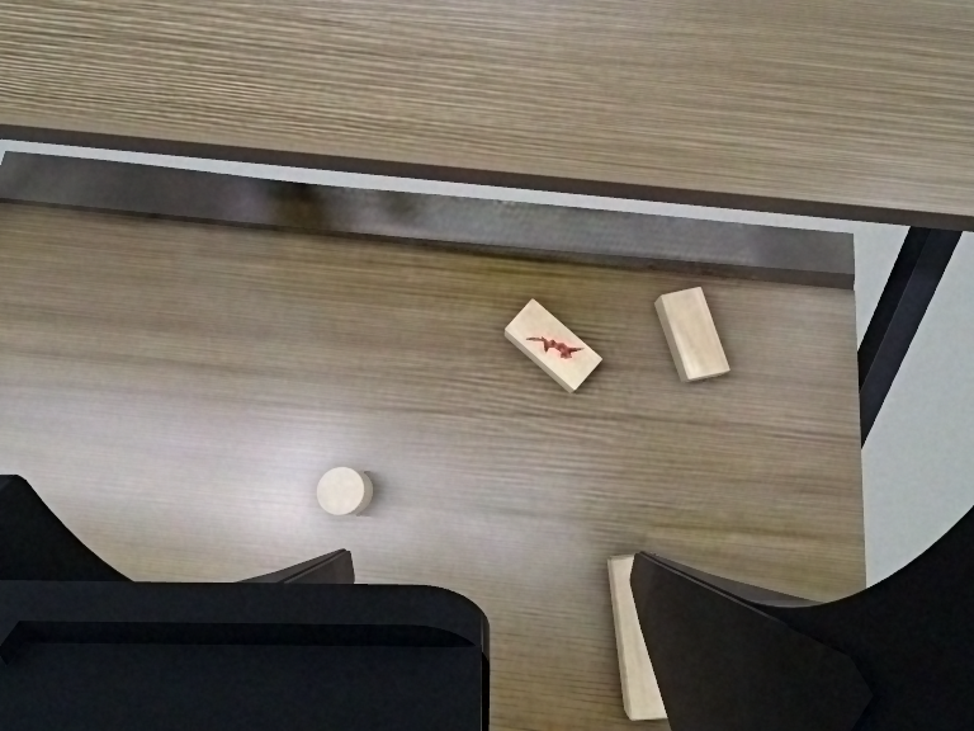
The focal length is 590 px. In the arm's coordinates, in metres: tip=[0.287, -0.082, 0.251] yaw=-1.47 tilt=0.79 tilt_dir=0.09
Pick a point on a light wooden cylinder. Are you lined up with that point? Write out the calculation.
Light wooden cylinder: at (343, 498)
Spot straight below the gripper: (485, 529)
Gap right in the image ≈ -0.087 m
Gap up in the image ≈ 0.019 m
Image right, in the arm's axes = (cos(yaw), sin(yaw)) = (cos(-1.47), sin(-1.47)) = (0.101, -0.995)
Image up, in the arm's axes = (-sin(yaw), cos(yaw)) = (0.995, 0.101)
Move = gap right × image right + gap up × image up = -0.087 × (0.101, -0.995) + 0.019 × (0.995, 0.101) = (0.010, 0.088) m
Goal = tip + move = (0.287, -0.082) + (0.010, 0.088) = (0.297, 0.006) m
Distance to move = √(0.010² + 0.088²) = 0.089 m
Lined up (within 0.02 m)? 0.089 ≥ 0.02, so no
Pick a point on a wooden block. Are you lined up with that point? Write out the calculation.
Wooden block: at (540, 338)
Spot straight below the gripper: (485, 529)
Gap right in the image ≈ 0.036 m
Gap up in the image ≈ 0.125 m
Image right, in the arm's axes = (cos(yaw), sin(yaw)) = (cos(-1.47), sin(-1.47)) = (0.101, -0.995)
Image up, in the arm's axes = (-sin(yaw), cos(yaw)) = (0.995, 0.101)
Move = gap right × image right + gap up × image up = 0.036 × (0.101, -0.995) + 0.125 × (0.995, 0.101) = (0.128, -0.023) m
Goal = tip + move = (0.287, -0.082) + (0.128, -0.023) = (0.415, -0.105) m
Distance to move = √(0.128² + (-0.023)²) = 0.130 m
Lined up (within 0.02 m)? 0.130 ≥ 0.02, so no
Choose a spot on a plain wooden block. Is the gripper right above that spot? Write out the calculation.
Plain wooden block: at (688, 326)
Spot straight below the gripper: (485, 529)
Gap right in the image ≈ 0.136 m
Gap up in the image ≈ 0.135 m
Image right, in the arm's axes = (cos(yaw), sin(yaw)) = (cos(-1.47), sin(-1.47)) = (0.101, -0.995)
Image up, in the arm's axes = (-sin(yaw), cos(yaw)) = (0.995, 0.101)
Move = gap right × image right + gap up × image up = 0.136 × (0.101, -0.995) + 0.135 × (0.995, 0.101) = (0.148, -0.122) m
Goal = tip + move = (0.287, -0.082) + (0.148, -0.122) = (0.435, -0.204) m
Distance to move = √(0.148² + (-0.122)²) = 0.192 m
Lined up (within 0.02 m)? 0.192 ≥ 0.02, so no
